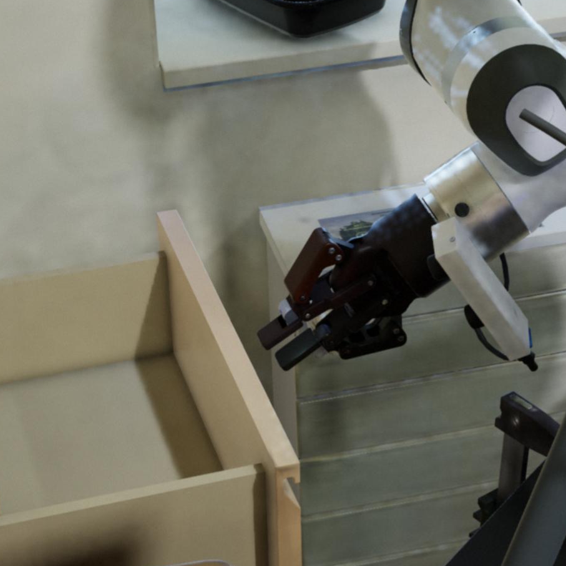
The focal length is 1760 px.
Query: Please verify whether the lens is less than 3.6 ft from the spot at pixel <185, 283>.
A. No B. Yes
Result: A
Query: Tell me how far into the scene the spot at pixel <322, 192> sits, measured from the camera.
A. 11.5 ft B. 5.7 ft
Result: B
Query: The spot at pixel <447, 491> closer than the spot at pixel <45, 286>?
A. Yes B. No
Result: B
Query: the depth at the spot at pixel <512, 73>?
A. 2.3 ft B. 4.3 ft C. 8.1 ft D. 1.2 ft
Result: B
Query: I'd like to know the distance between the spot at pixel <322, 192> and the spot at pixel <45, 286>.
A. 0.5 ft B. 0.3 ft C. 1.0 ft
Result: C
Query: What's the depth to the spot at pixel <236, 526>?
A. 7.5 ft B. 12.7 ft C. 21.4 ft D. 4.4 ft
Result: D
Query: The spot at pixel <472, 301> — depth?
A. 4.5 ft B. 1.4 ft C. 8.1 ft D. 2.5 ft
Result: A
